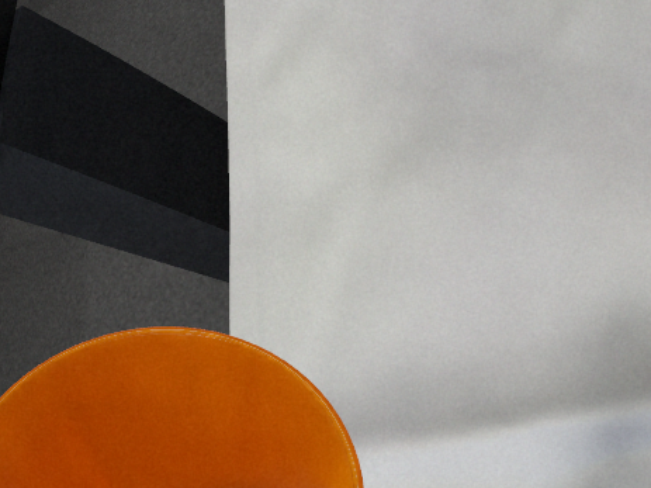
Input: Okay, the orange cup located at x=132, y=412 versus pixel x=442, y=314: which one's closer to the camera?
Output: orange cup located at x=132, y=412
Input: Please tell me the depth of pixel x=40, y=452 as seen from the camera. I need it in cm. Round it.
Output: 10
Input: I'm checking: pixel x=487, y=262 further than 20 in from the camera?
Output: no
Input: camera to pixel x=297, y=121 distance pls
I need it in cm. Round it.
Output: 34
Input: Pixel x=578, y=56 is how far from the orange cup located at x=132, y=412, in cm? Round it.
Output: 25
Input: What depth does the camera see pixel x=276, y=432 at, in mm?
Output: 111
